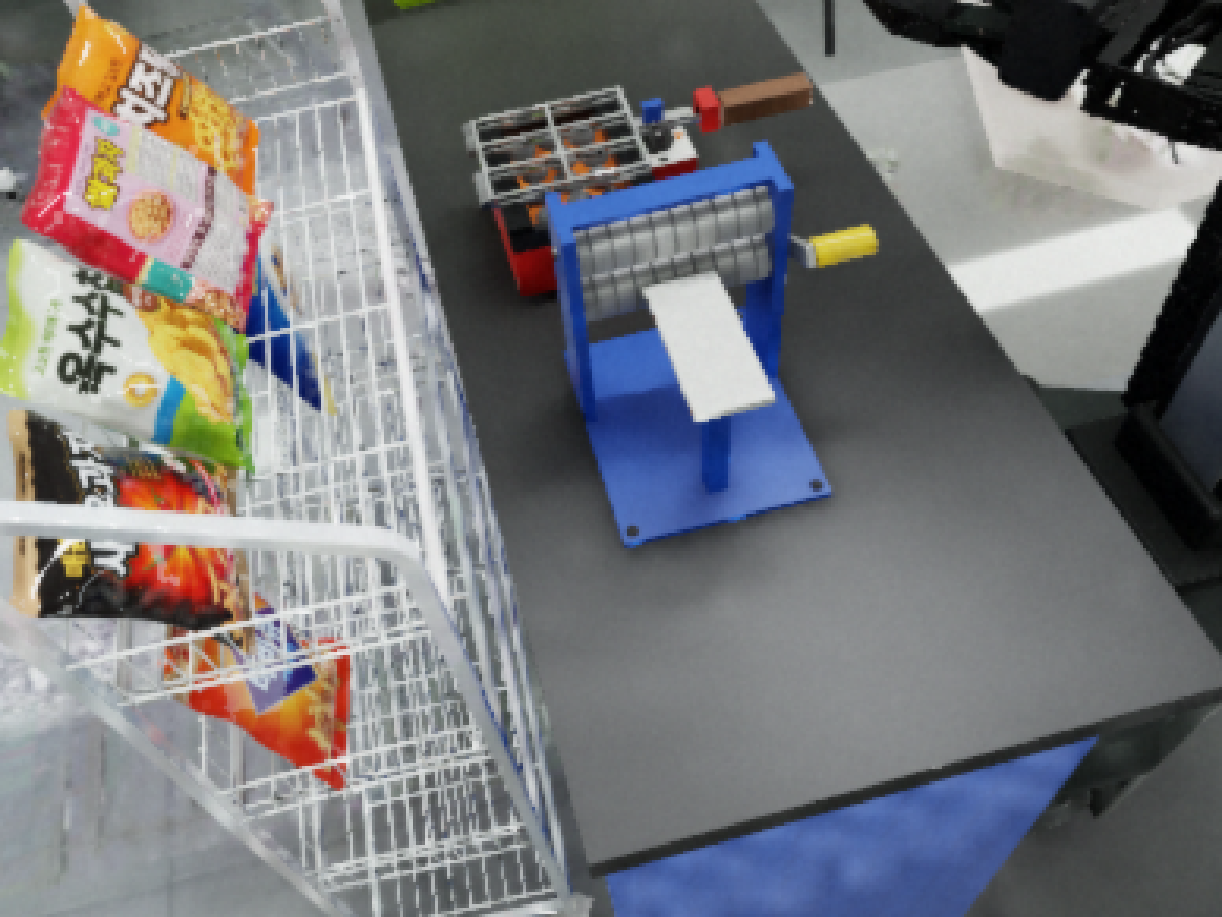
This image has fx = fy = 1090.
I want the one farther from the camera, the roller at (x=710, y=231) or the pink snack at (x=152, y=187).

pink snack

Report the longest visible dimension of the green chip snack bag at (x=187, y=408). (in millimetres) Number only.

218

distance camera the green chip snack bag at (x=187, y=408)
(in millimetres) Number only.

875

